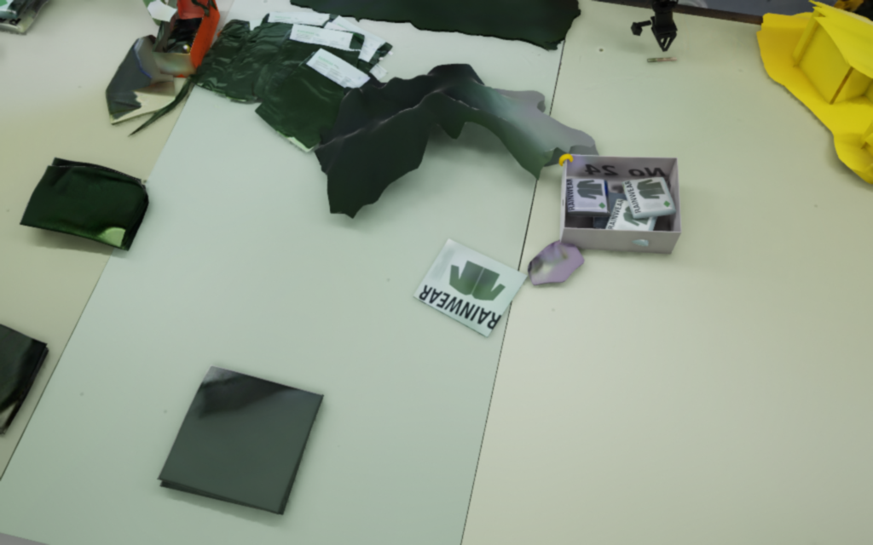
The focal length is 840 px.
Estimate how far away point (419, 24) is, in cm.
295.9
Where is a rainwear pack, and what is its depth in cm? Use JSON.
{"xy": [581, 191], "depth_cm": 248.6}
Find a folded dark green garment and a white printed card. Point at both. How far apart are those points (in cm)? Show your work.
Folded dark green garment: pixel (112, 193), depth ≈ 253.2 cm
White printed card: pixel (485, 289), depth ≈ 242.7 cm
Gap in the image plane ≈ 115.8 cm
Depth gap = 253.2 - 242.7 = 10.5 cm
Total distance = sqrt(gap in the image plane^2 + depth gap^2) = sqrt(115.8^2 + 10.5^2) = 116.3 cm
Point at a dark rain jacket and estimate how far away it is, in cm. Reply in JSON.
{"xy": [390, 145], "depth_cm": 256.9}
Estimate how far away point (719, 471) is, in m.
2.159
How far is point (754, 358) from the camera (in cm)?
231.4
